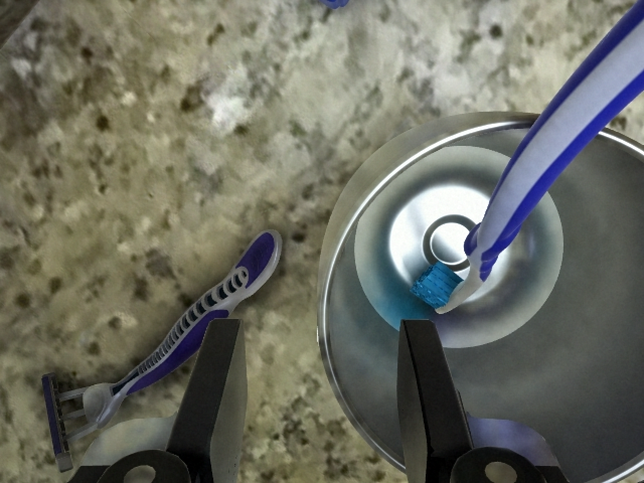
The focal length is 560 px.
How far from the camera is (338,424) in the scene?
0.232 m

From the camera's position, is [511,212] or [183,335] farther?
[183,335]

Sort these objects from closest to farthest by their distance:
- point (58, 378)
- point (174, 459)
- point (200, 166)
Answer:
point (174, 459)
point (200, 166)
point (58, 378)

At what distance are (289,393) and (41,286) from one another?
114mm

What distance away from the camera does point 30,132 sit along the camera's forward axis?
22.6 centimetres

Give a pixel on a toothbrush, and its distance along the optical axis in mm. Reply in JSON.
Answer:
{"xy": [560, 144], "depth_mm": 87}

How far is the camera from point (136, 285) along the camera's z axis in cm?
23.1

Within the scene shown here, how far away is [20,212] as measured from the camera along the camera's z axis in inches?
9.12

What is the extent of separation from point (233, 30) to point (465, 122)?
0.437ft

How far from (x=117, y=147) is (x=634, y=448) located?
0.200 metres

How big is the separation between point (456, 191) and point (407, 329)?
10.3cm

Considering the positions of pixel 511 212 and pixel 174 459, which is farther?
pixel 511 212

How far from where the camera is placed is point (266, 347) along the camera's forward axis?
23.0cm

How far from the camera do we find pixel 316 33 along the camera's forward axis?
209mm

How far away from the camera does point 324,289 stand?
110mm

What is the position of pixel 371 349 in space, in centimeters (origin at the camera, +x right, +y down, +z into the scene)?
(1.5, 3.4, 17.3)

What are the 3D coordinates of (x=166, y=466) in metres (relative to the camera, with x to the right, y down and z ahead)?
(-0.020, 0.029, 0.072)

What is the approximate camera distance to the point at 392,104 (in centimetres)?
21.0
